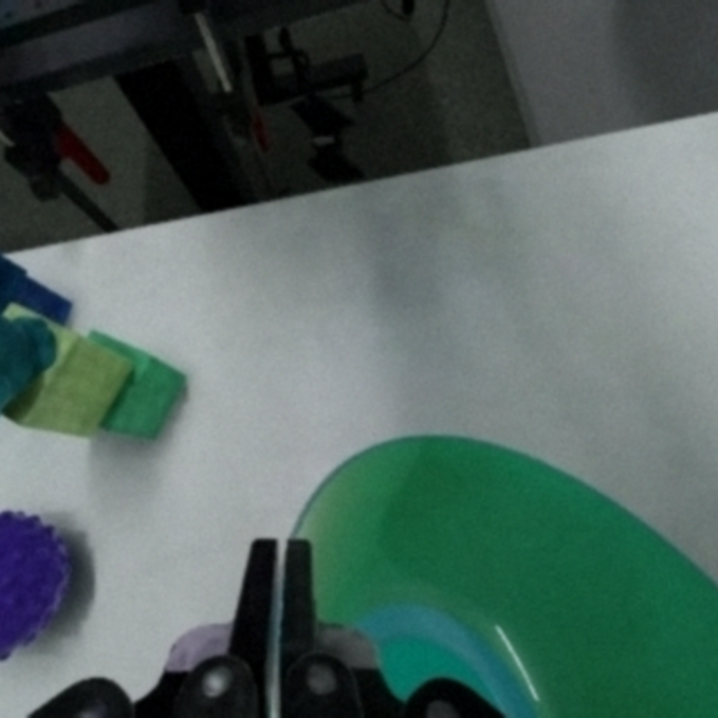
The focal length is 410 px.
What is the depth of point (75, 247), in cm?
37.9
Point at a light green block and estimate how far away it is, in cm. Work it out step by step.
Location: (79, 360)
Opposite edges: (25, 428), (72, 332)
Span in the image = √((72 − 25)² + (428 − 332)²) = 107 px
Real span ≈ 5.4 cm
Distance = focal length × real span ÷ span in the image = 410 × 5.4 ÷ 107 = 20.7 cm
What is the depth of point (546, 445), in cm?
25.2
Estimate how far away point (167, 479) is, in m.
0.29
